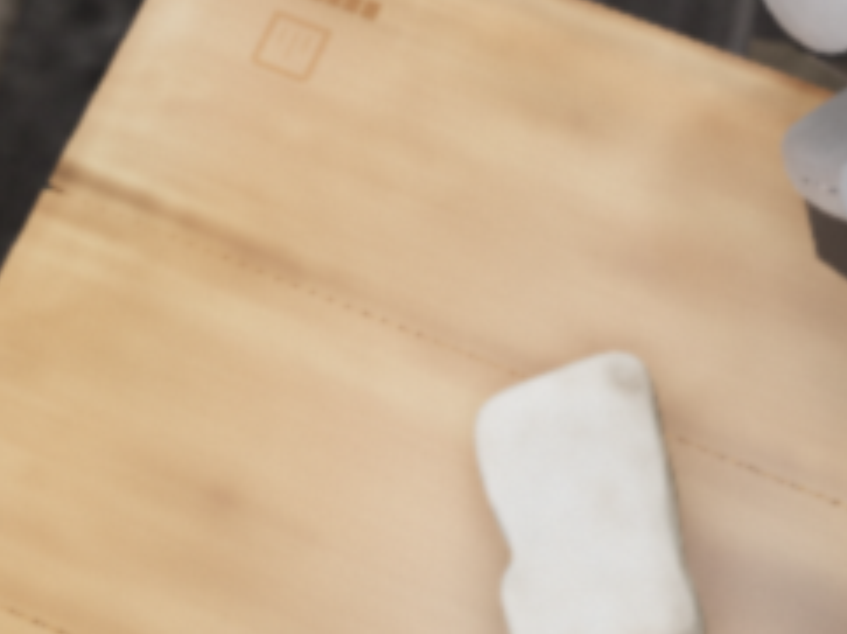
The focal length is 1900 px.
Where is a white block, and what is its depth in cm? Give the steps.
Location: (596, 467)
Edges: (504, 538), (678, 502)
Size in the image = √((678 - 504)² + (538 - 502)²) = 178 px
True size ≈ 6.2 cm
Distance = focal length · true size / size in the image = 1900 · 6.2 / 178 = 66.2 cm
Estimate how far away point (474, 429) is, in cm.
69.6
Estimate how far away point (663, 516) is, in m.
0.660
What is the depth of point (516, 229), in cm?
71.8
